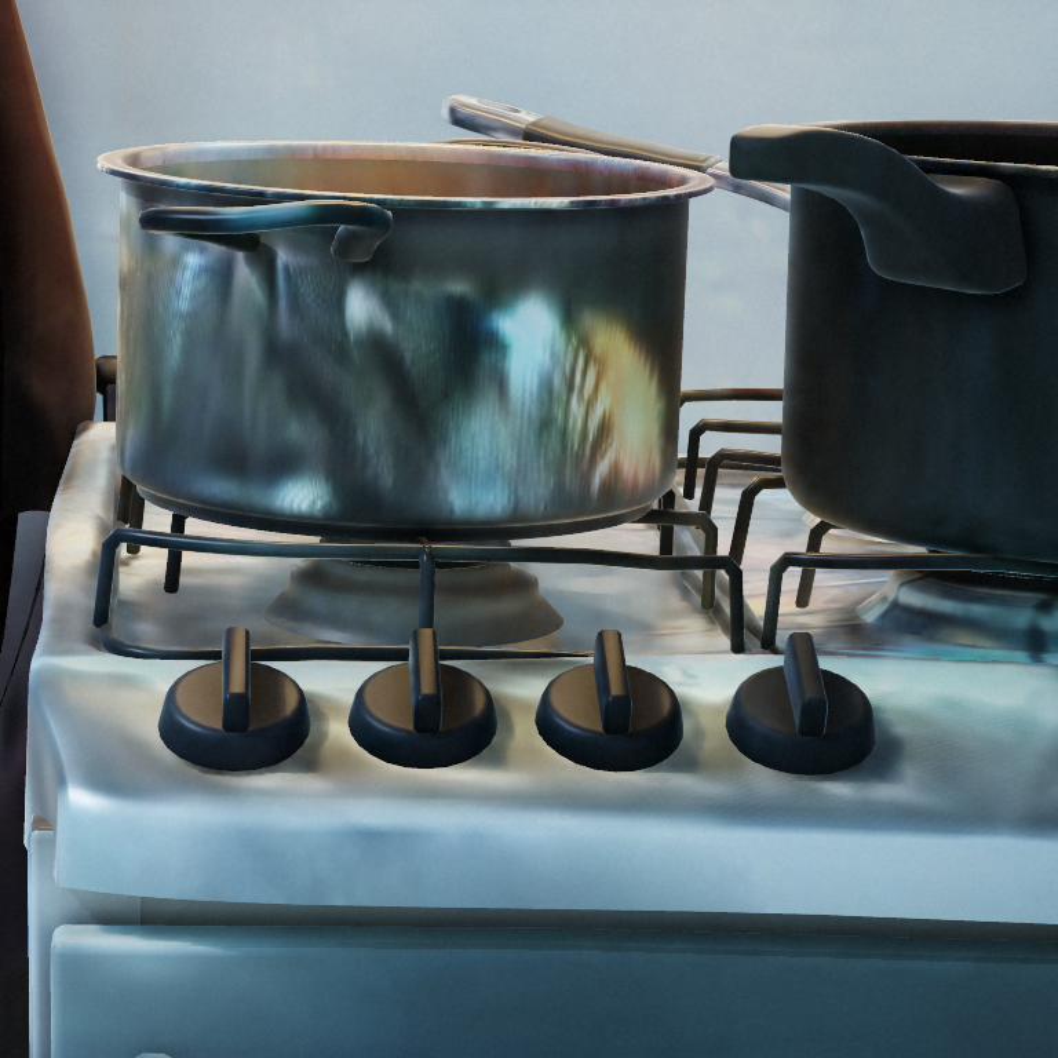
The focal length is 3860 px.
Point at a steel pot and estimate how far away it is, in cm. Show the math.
Pixel: (514, 331)
Opposite edges: (117, 339), (682, 339)
Size in the image = 682 - 117 = 565 px
Actual size ~ 19.5 cm
Distance = focal length * actual size / size in the image = 3860 * 19.5 / 565 = 133.2 cm
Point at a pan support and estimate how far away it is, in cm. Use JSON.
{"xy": [106, 588], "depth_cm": 130.0}
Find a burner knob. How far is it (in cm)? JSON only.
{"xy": [416, 696], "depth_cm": 119.9}
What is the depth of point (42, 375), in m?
1.691
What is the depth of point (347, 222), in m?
1.211
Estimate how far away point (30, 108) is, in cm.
169.5
